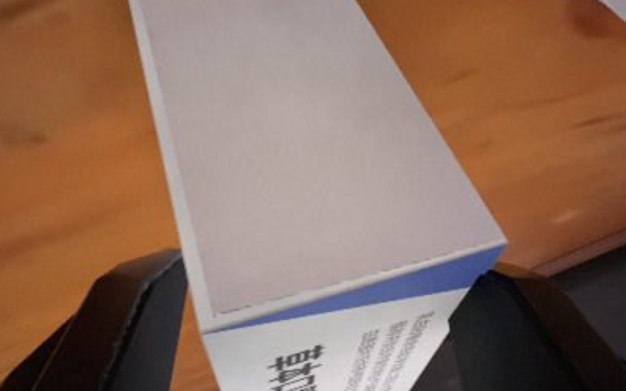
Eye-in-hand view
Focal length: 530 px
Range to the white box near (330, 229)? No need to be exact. 8 centimetres
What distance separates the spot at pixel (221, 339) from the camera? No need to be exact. 7 centimetres
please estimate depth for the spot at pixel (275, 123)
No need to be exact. 9 centimetres
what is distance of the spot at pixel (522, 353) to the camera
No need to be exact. 7 centimetres
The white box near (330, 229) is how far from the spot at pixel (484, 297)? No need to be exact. 3 centimetres
